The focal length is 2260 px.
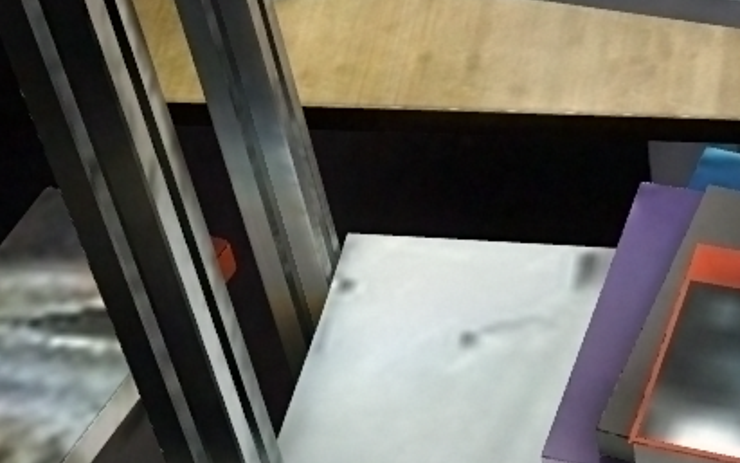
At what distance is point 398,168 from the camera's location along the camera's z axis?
95.97 inches

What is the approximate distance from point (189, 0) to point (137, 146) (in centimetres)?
20.0

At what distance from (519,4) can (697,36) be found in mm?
117

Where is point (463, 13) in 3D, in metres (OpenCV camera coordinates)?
(0.059, -0.137, 1.417)

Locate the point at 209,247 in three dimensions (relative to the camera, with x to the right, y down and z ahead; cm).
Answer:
(-7.9, 0.8, 112.0)

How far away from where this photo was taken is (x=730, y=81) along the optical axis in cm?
134.3

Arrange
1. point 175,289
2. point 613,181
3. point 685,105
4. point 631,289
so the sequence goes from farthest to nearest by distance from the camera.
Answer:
point 613,181 > point 685,105 > point 631,289 > point 175,289

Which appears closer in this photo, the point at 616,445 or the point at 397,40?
the point at 616,445

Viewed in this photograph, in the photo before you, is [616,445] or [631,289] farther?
[631,289]

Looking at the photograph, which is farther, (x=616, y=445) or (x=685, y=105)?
(x=685, y=105)

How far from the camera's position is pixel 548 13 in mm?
1406

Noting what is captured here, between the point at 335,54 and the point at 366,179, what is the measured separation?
1.027 metres

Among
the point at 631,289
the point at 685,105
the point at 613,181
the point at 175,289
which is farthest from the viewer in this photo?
the point at 613,181

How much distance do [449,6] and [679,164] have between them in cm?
17.7

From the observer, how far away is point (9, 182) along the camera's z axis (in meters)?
2.510

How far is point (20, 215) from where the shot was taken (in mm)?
2474

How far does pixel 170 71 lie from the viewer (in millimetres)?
1421

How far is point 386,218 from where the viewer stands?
239.1 cm

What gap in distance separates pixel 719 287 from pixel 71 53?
339 mm

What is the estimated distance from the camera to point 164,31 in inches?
56.95

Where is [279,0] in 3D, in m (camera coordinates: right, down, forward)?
(-0.058, -0.148, 1.450)

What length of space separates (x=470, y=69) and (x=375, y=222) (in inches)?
39.87

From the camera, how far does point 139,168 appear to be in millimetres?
1022
